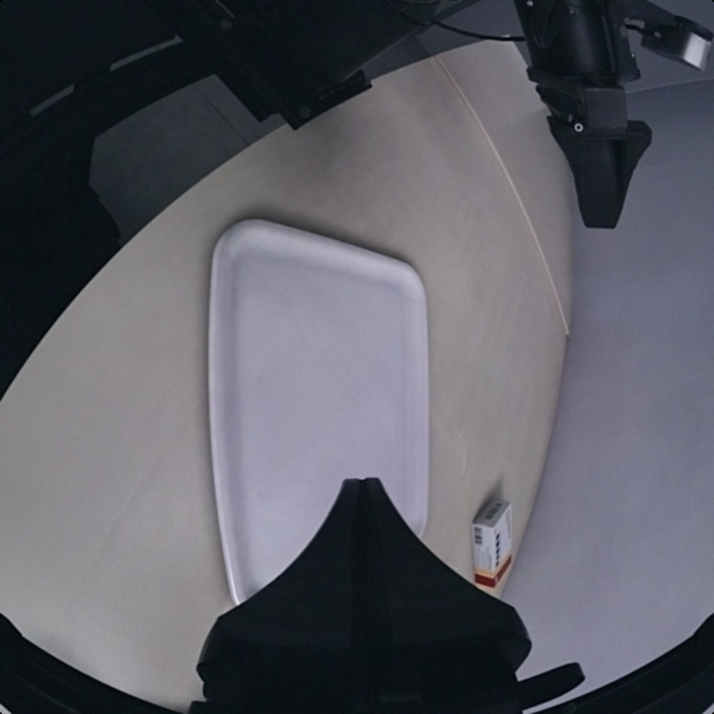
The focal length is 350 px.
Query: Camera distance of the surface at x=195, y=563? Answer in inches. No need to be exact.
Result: It's roughly 7 in from the lens.
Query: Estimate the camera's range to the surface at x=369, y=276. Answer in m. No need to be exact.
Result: The surface at x=369, y=276 sits about 0.27 m away.
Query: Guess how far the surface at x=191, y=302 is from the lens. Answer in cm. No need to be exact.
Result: Looks like 18 cm.
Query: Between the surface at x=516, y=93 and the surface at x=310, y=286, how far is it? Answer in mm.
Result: I'd say 1056 mm.
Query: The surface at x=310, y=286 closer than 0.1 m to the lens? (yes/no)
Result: no
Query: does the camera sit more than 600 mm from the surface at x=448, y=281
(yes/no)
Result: no
